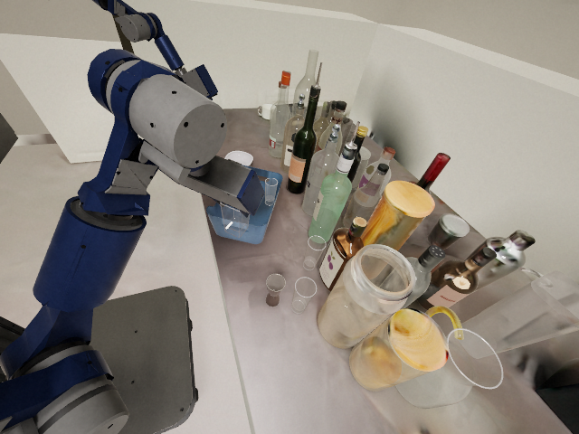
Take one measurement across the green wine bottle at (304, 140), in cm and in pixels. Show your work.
Real span ≈ 30.8 cm
Edges: (295, 194), (312, 101)
Span in pixels = sqrt((312 - 295)^2 + (194 - 101)^2) = 95 px
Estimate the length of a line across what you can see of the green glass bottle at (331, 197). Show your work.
Real span ≈ 7.0 cm
Edges: (319, 193), (346, 202)
Span in pixels = sqrt((346 - 319)^2 + (202 - 193)^2) = 28 px
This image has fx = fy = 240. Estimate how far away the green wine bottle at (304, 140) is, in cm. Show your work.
Distance from the camera = focal length * real span / span in pixels = 240 * 30.8 / 95 = 77.8 cm
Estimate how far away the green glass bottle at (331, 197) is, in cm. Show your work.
Distance from the camera = focal length * real span / span in pixels = 240 * 7.0 / 28 = 60.0 cm
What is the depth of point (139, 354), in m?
0.900
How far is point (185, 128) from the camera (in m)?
0.159
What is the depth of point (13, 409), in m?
0.179
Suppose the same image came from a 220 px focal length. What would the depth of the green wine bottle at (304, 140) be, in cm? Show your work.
Distance from the camera = focal length * real span / span in pixels = 220 * 30.8 / 95 = 71.3 cm
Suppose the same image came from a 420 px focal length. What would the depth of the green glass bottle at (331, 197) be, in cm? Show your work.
Distance from the camera = focal length * real span / span in pixels = 420 * 7.0 / 28 = 105.0 cm
